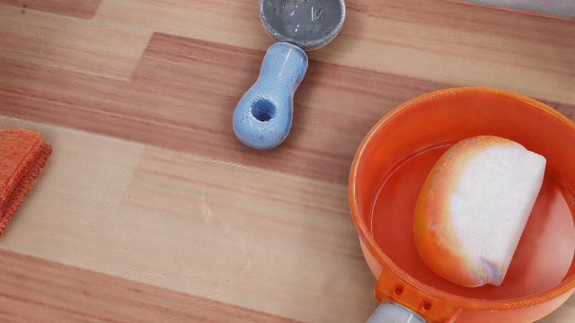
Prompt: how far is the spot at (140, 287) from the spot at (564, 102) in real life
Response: Approximately 0.185 meters

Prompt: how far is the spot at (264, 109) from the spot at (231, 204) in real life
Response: Approximately 0.041 meters

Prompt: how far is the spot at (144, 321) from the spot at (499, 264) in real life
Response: Approximately 0.125 meters

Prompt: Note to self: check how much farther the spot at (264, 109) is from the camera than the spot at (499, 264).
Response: Approximately 0.059 meters

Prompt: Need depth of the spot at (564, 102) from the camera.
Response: Approximately 0.365 meters

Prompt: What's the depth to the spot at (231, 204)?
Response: Approximately 0.345 meters

